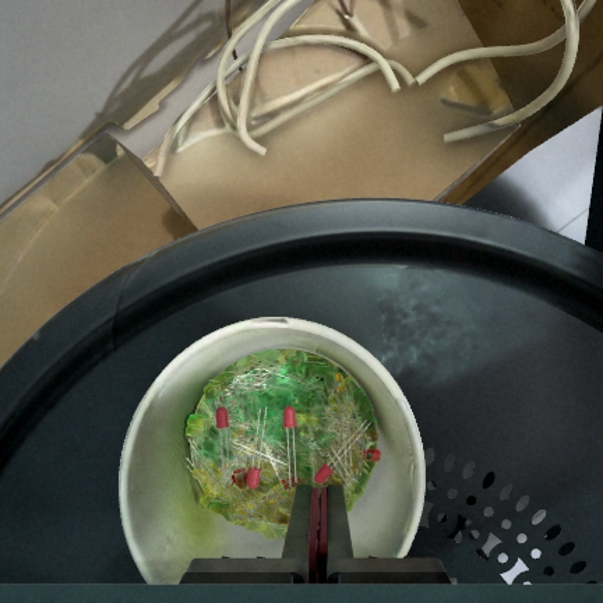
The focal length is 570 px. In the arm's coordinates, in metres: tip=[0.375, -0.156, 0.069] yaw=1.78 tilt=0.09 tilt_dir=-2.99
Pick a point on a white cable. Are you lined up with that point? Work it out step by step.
White cable: at (568, 28)
Where the gripper would land: (320, 471)
Gap right in the image ≈ 0.142 m
Gap up in the image ≈ 0.230 m
Image right, in the arm's axes = (cos(yaw), sin(yaw)) = (cos(1.78), sin(1.78)) = (-0.208, 0.978)
Image up, in the arm's axes = (-sin(yaw), cos(yaw)) = (-0.978, -0.208)
Move = gap right × image right + gap up × image up = 0.142 × (-0.208, 0.978) + 0.230 × (-0.978, -0.208) = (-0.254, 0.091) m
Goal = tip + move = (0.375, -0.156) + (-0.254, 0.091) = (0.121, -0.065) m
Distance to move = √((-0.254)² + 0.091²) = 0.270 m
Lined up (within 0.02 m)? 0.270 ≥ 0.02, so no
